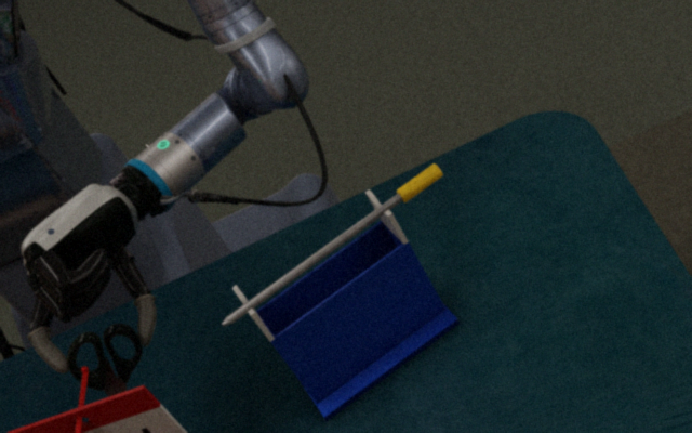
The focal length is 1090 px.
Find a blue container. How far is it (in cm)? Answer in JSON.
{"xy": [341, 330], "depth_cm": 102.2}
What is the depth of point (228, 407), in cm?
111.3
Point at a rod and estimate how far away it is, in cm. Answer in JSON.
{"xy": [429, 178], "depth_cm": 100.0}
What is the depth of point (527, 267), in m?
1.077
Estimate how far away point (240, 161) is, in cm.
268.4
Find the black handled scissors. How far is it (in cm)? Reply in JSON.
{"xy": [109, 382], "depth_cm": 98.7}
